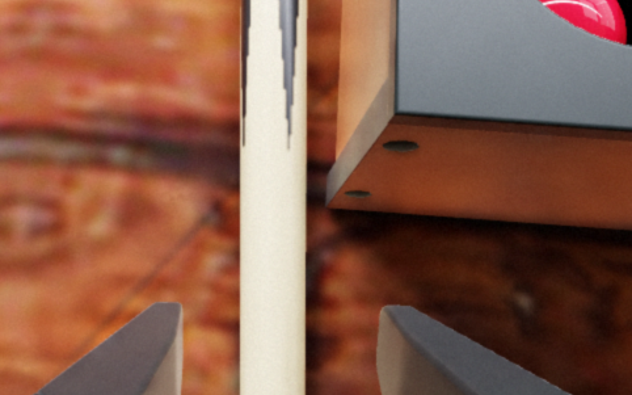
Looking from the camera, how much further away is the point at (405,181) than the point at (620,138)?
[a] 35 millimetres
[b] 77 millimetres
a
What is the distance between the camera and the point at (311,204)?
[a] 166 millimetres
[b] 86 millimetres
a
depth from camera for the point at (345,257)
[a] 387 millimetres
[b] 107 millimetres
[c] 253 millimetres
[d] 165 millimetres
d
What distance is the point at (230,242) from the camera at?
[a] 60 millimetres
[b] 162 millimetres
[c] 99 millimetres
b
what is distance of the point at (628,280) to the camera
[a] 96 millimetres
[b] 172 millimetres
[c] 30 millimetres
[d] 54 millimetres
b
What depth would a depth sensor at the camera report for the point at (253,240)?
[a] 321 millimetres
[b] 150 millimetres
b
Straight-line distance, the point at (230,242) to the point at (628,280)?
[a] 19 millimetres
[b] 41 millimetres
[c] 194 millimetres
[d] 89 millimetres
d
